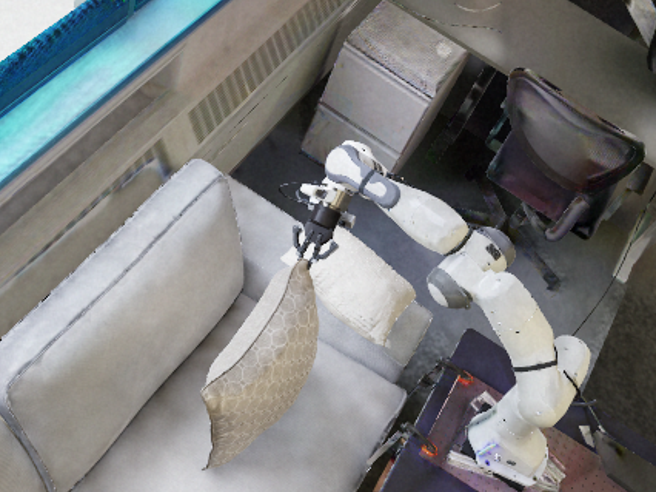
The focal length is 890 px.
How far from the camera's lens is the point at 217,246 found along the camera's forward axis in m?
2.56

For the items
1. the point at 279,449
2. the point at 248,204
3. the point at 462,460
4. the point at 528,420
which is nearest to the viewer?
the point at 528,420

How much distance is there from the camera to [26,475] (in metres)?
2.11

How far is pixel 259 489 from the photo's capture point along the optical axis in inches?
95.74

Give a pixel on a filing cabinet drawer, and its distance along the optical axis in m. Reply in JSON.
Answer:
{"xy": [365, 85], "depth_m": 3.319}

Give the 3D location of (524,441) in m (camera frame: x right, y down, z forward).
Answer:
(0.488, 0.485, 2.196)

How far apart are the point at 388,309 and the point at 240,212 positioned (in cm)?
57.9

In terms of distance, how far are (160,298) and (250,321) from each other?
0.28 meters

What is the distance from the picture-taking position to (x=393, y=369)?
2.73 metres

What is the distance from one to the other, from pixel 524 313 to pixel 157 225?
100.1 centimetres

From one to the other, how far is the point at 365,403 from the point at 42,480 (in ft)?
3.15

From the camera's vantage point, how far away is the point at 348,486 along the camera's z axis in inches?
99.90

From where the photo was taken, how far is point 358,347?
2756 millimetres

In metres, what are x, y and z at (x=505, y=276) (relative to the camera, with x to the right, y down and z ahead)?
(0.390, 0.068, 1.954)

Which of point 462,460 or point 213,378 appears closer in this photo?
point 213,378

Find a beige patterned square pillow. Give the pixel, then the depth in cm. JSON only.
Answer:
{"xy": [248, 387], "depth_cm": 211.5}

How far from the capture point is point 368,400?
2689mm

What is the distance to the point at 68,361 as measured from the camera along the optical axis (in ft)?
6.91

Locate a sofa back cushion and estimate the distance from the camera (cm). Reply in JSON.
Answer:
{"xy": [85, 343], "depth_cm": 214.6}

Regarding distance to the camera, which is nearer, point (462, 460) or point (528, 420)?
point (528, 420)
